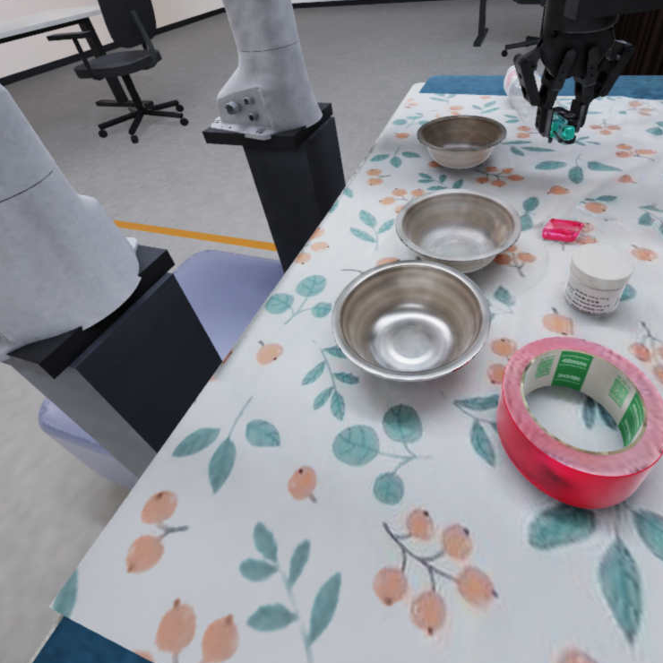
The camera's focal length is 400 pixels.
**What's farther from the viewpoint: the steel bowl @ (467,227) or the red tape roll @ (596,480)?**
The steel bowl is the more distant one.

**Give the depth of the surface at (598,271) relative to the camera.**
About 322mm from the camera.

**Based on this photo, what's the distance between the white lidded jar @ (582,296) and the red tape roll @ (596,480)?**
roughly 174mm

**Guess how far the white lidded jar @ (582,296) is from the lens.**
I'd say 343mm.

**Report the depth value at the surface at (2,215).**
Depth: 360mm.

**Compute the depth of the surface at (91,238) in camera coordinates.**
Looks like 428mm.

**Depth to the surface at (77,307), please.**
I'd estimate 435mm.

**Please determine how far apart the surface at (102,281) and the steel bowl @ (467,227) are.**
About 405mm.

